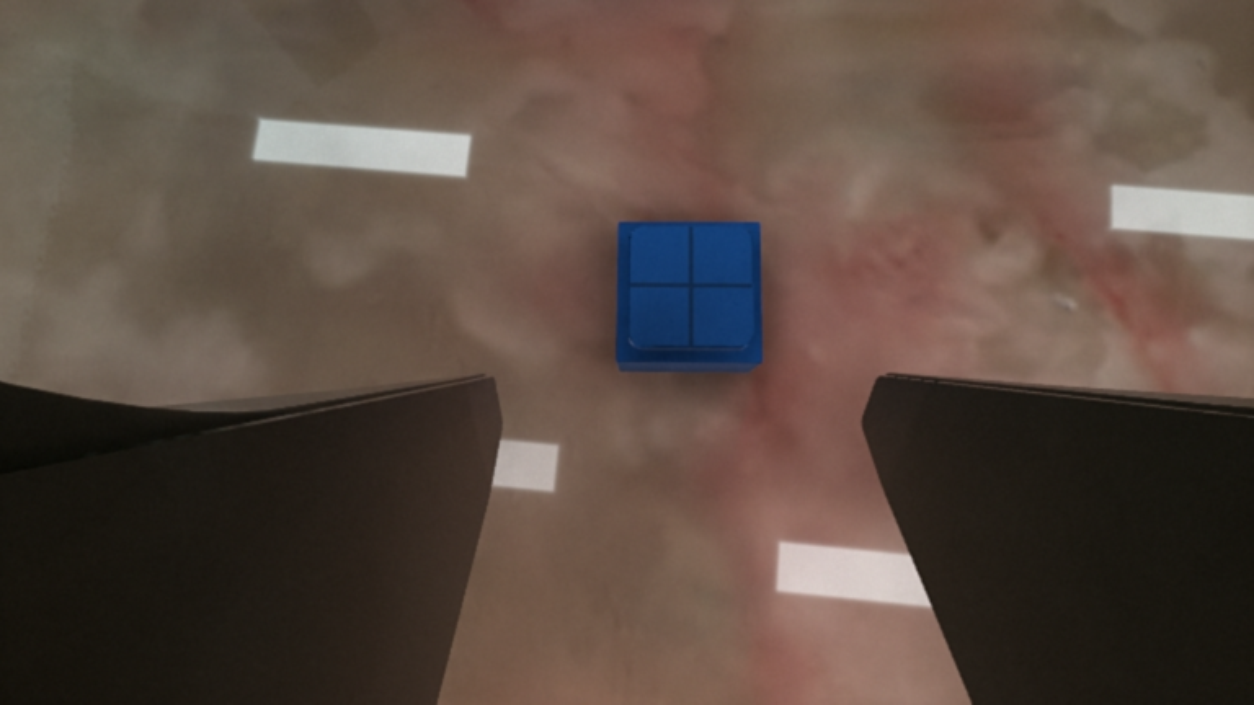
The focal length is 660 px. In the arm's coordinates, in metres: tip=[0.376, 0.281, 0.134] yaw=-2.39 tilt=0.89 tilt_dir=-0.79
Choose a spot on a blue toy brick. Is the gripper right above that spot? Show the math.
Blue toy brick: at (667, 273)
Going straight down, the gripper lands at: (670, 413)
Error right in the picture: about -0.002 m
Error up in the picture: about 0.028 m
Picture right, in the arm's axes = (cos(yaw), sin(yaw)) = (cos(-2.39), sin(-2.39)) = (-0.731, -0.683)
Picture up, in the arm's axes = (-sin(yaw), cos(yaw)) = (0.683, -0.731)
Move = error right * picture right + error up * picture up = -0.002 * (-0.731, -0.683) + 0.028 * (0.683, -0.731) = (0.021, -0.019) m
Target = tip + move = (0.376, 0.281) + (0.021, -0.019) = (0.397, 0.262) m
Distance to move = sqrt(0.021^2 + (-0.019)^2) = 0.028 m
Lined up (within 0.02 m)? 0.028 >= 0.02, so no
